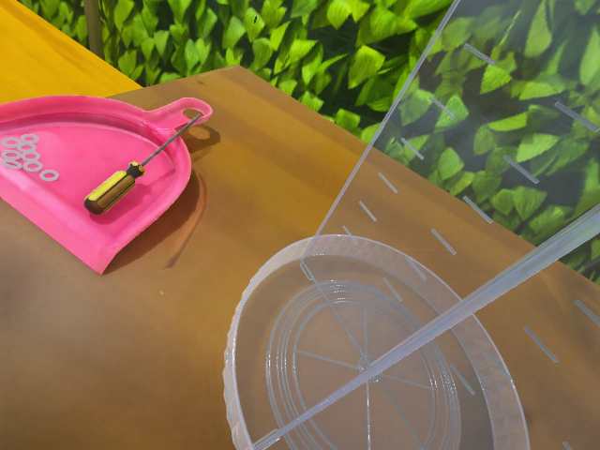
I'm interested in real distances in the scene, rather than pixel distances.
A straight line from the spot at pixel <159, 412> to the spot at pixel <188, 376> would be 1.0 in long.
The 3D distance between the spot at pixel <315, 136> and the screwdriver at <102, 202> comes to 12.5 in.
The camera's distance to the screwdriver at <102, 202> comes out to 9.9 in.
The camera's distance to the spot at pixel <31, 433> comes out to 6.5 in.
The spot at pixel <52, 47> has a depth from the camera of 22.1 in.
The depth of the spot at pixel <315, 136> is 19.1 in.
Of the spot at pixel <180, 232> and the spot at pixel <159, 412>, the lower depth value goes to the spot at pixel <159, 412>.
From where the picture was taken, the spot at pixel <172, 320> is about 9.0 in away.
